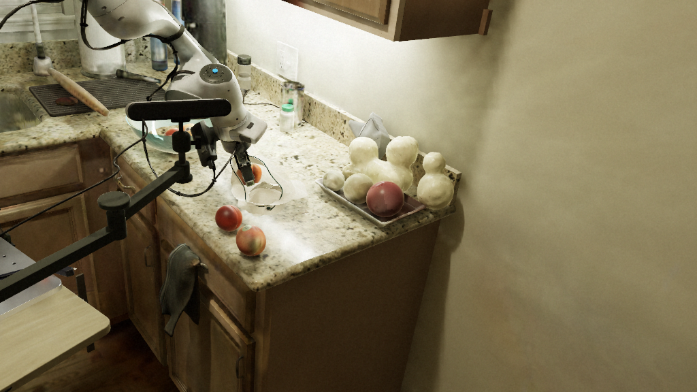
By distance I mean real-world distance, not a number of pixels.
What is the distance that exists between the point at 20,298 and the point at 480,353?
1199mm

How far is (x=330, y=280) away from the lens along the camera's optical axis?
1353 millimetres

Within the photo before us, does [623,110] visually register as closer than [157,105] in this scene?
No

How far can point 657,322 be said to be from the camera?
1173 millimetres

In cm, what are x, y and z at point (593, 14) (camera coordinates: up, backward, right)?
(37.6, -111.7, 50.8)

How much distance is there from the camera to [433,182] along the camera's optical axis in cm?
142.5

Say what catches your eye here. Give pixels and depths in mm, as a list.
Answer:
- small clear jar (241, 60): 2046 mm
- grey towel (178, 280): 1356 mm
- white bag (266, 189): 1363 mm

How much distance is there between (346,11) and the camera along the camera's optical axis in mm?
1199

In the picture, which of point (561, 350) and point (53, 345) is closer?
point (53, 345)

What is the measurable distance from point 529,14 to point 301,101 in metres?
0.85

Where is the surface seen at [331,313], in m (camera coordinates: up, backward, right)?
(-0.311, -1.425, -0.044)

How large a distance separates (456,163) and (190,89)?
0.72 metres

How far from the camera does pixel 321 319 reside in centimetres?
140.6

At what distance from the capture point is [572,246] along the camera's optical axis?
1284mm

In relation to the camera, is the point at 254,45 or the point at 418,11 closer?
the point at 418,11

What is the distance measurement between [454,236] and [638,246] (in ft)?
1.67

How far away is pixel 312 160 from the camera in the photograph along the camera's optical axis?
1669 mm

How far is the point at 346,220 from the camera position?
1.39m
